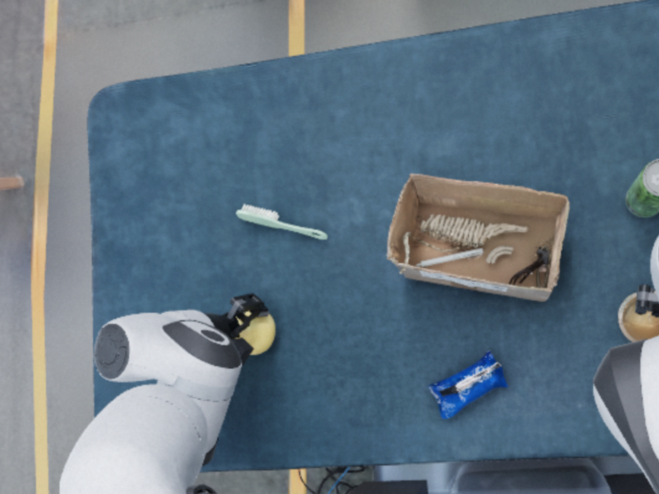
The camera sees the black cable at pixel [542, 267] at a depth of 45 in.
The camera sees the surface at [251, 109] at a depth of 52 in.
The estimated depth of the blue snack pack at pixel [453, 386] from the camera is 44 in.
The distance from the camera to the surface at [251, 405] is 49 in.
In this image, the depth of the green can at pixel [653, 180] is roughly 39 in.
